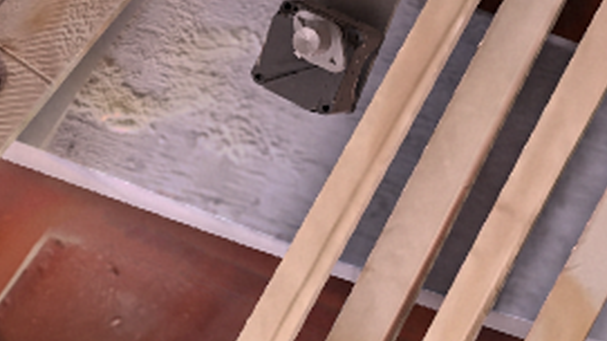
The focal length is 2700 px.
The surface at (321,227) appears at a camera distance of 82.9 cm.
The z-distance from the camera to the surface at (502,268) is 83.4 cm.
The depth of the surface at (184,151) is 85.8 cm.
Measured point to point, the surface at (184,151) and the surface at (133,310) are 5.8 cm apart.
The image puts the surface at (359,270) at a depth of 84.5 cm.
